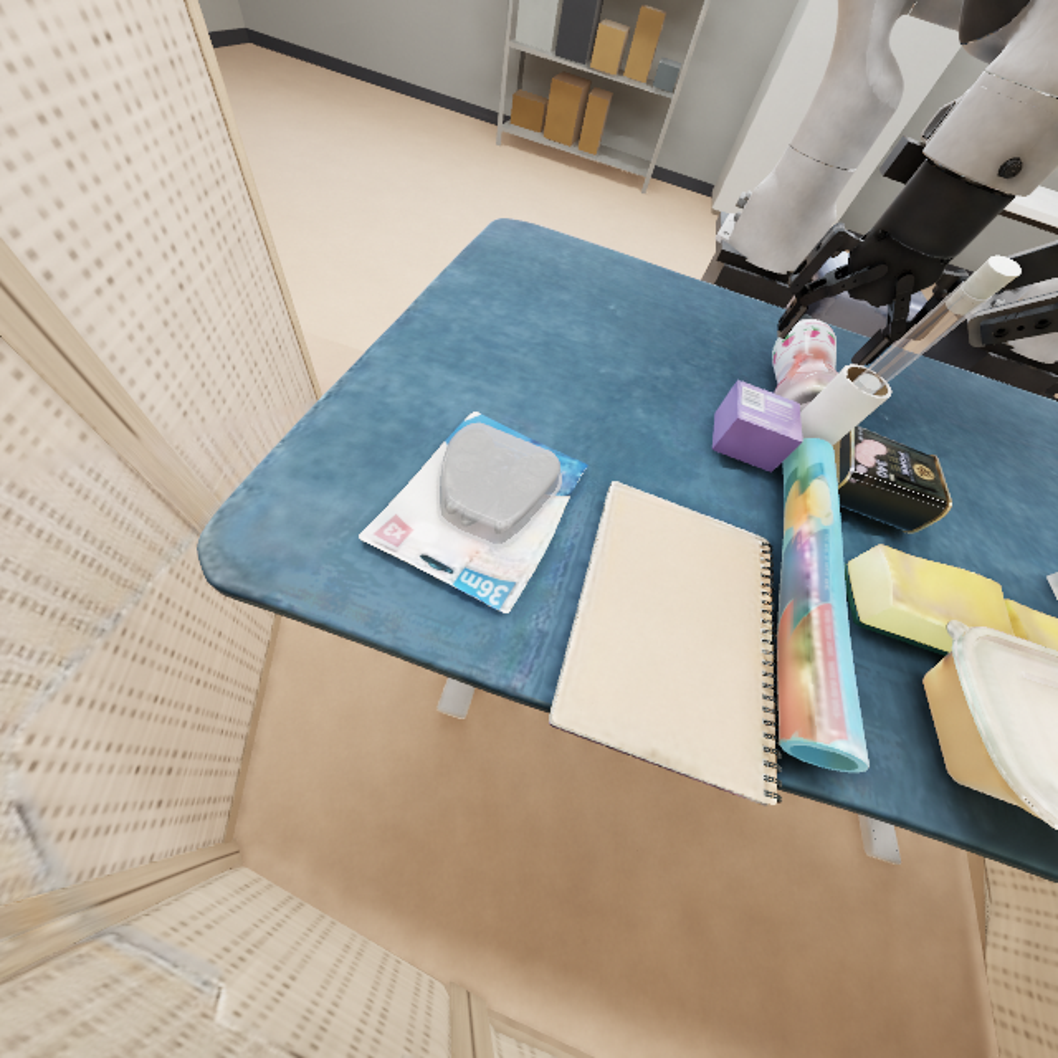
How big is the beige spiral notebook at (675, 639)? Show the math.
Real size ≈ 15.4 cm
Opposite edges: (575, 613), (776, 666)
Size in pixels = √((776 − 575)² + (666 − 613)²) = 208 px
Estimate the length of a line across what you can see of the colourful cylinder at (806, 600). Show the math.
Real size ≈ 27.9 cm
Opposite edges: (790, 453), (825, 768)
Size in pixels = √((825 − 790)² + (768 − 453)²) = 317 px
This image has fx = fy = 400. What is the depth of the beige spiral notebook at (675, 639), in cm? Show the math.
Depth = focal length × real size / size in pixels = 400 × 15.4 / 208 = 29.6 cm
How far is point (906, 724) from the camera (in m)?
0.297
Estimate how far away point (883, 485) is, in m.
0.377
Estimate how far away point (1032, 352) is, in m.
0.691
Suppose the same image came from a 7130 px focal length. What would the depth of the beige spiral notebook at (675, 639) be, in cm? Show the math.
Depth = focal length × real size / size in pixels = 7130 × 15.4 / 208 = 527.9 cm
